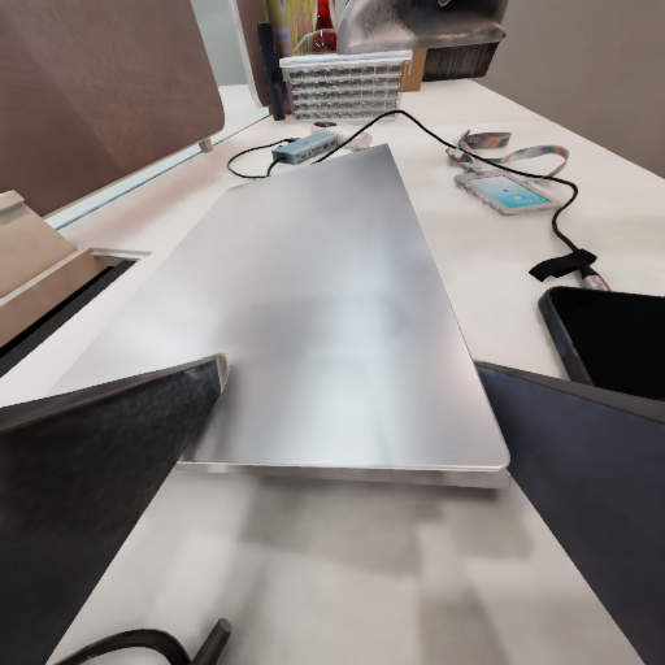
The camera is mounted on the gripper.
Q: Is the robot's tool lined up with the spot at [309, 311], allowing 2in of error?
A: Yes
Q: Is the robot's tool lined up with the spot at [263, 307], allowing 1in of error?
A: No
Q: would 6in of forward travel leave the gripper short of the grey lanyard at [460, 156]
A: Yes
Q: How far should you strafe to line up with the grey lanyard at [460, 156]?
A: 7.3in to the right
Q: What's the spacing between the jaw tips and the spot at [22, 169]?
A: 15.3in
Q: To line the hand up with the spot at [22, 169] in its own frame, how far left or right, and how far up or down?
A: 12.5in to the left and 5.3in up
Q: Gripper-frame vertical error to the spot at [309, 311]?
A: 0.8in up
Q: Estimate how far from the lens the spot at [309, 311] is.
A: 4.0in
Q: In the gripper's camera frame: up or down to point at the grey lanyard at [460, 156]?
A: Up
